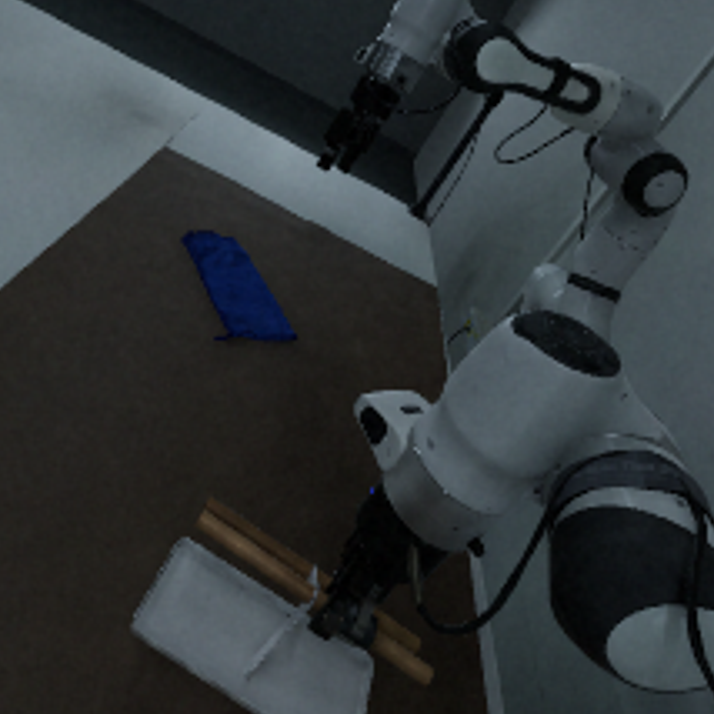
[INFO] nearer to lens (the white stand @ 225,612 / the blue towel @ 228,268): the white stand
[INFO] the point at 392,555 depth (from camera): 1.7 ft
[INFO] real distance the white stand @ 225,612 to the point at 522,258: 7.1 ft
